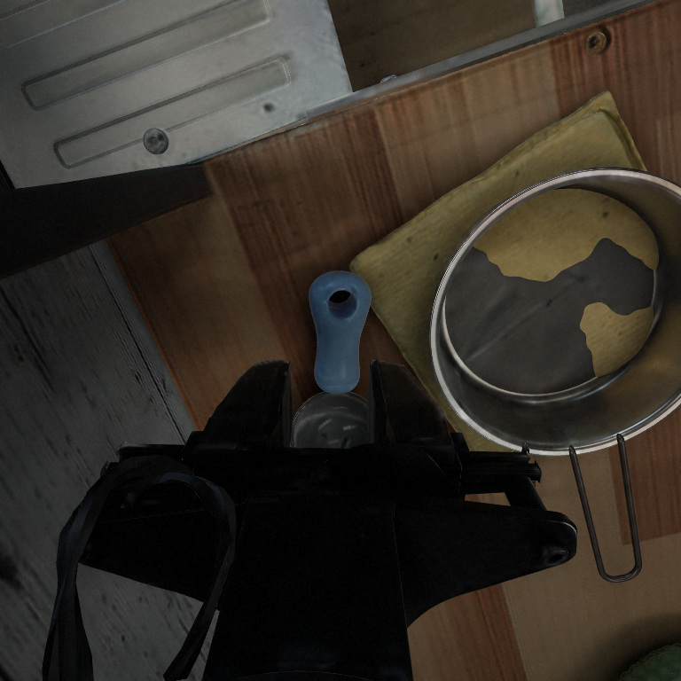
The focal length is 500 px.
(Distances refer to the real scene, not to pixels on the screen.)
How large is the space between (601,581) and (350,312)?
0.190m

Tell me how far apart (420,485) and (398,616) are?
3.5cm

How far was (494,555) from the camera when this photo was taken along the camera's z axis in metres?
0.101

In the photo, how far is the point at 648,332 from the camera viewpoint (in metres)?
0.192

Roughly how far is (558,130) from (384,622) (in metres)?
0.160

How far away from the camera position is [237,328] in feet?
0.654

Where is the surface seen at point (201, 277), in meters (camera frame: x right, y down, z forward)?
(-0.053, -0.024, 0.192)

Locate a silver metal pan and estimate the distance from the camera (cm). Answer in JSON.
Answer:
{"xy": [524, 344], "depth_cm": 19.5}

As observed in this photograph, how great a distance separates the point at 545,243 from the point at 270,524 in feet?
0.463

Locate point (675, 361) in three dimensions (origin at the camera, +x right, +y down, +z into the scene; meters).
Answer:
(0.119, 0.007, 0.179)

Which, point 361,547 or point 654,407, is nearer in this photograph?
point 361,547

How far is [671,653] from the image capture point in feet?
0.808

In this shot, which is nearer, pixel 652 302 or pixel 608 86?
pixel 608 86

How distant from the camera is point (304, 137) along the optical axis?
6.83 inches

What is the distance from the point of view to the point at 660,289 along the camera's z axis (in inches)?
7.32

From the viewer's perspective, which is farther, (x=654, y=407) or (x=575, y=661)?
(x=575, y=661)

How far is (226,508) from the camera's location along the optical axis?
0.070 meters

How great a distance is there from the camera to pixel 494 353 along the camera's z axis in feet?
0.644
